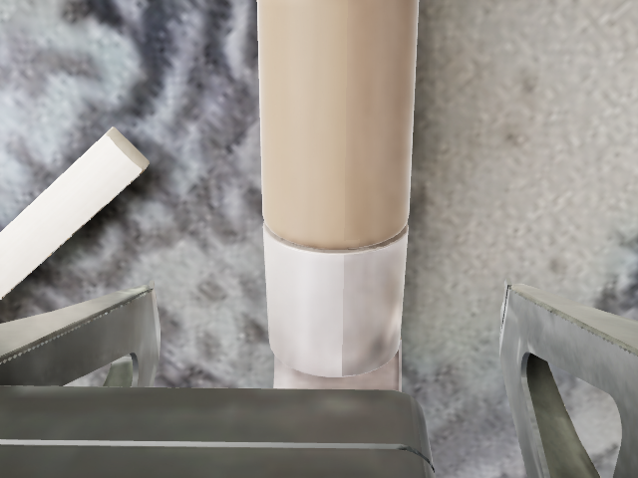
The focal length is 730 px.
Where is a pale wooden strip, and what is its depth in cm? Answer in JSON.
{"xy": [52, 217], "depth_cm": 17.4}
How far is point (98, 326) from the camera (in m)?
0.12
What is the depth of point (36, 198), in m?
0.18
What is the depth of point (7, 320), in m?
0.19
